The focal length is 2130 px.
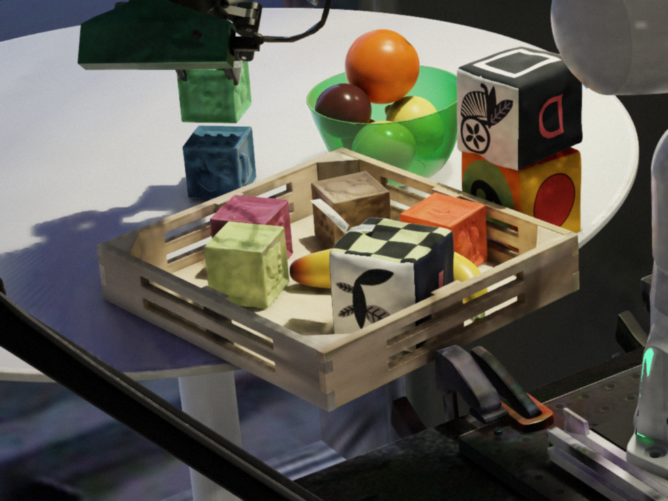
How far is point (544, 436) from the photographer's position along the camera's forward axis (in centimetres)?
163.7

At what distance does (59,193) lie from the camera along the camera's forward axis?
2.07 m

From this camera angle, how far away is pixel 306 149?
2.13m

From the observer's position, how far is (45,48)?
246.5 cm

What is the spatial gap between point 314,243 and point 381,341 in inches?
10.94

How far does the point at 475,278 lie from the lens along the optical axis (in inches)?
67.52

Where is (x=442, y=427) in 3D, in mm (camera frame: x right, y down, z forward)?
(86, 140, 1689)

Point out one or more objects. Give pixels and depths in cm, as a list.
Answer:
- blue cube [212,162]: 201.3 cm
- orange [394,57]: 202.0 cm
- wooden box [342,370]: 163.6 cm
- lime block [257,268]: 179.3 cm

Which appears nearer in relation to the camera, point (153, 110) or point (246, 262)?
point (246, 262)

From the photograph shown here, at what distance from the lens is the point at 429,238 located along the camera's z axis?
172.2 centimetres

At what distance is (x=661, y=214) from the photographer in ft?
4.88

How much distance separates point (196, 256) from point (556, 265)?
13.05 inches

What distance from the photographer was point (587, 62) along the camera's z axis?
1385 mm

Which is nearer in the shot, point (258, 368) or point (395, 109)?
point (258, 368)

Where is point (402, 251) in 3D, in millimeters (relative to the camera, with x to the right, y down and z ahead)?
(55, 1, 1701)

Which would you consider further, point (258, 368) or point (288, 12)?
point (288, 12)

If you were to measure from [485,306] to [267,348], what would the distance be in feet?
0.61

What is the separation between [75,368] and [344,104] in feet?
2.99
